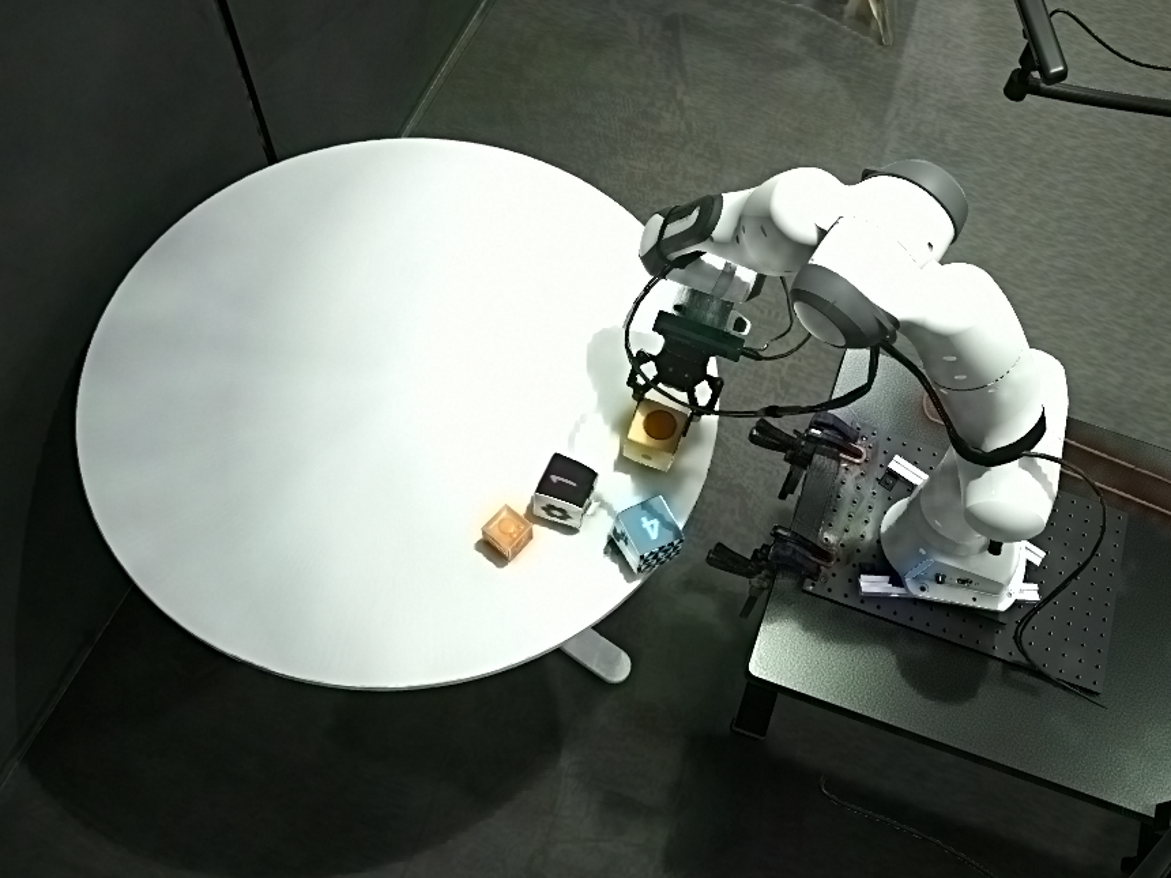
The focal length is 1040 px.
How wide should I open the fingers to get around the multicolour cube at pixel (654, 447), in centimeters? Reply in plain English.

About 8 cm across.

